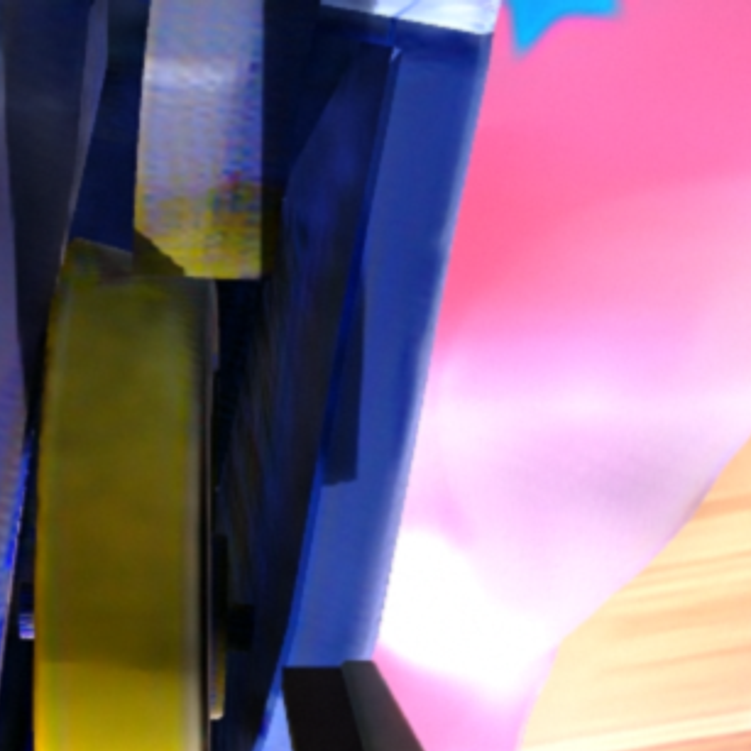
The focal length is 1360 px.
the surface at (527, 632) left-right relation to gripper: right
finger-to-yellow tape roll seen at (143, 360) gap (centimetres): 4.9
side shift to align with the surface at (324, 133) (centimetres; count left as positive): -2.9
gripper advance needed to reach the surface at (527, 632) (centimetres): 10.7
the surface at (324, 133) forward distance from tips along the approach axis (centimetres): 4.2
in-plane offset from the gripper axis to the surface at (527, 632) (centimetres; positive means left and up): -8.2, -3.1
